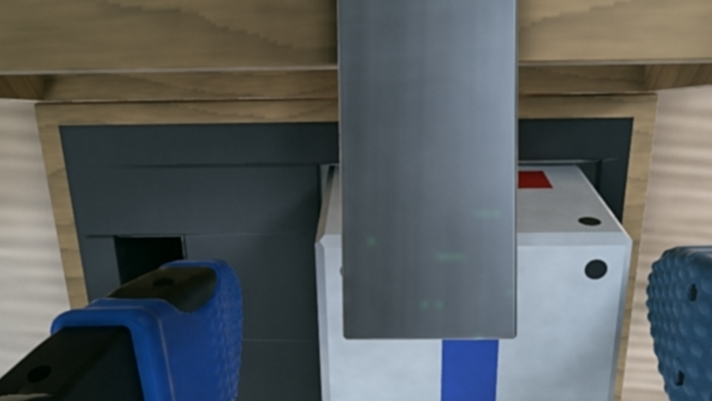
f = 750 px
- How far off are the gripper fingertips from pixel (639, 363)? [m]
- Close to 0.086 m.
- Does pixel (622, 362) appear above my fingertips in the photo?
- No.
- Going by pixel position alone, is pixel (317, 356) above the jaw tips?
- No.
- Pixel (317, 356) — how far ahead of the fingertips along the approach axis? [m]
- Around 0.017 m to go.
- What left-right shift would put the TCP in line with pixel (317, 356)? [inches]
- Roughly 0.9 in to the left.
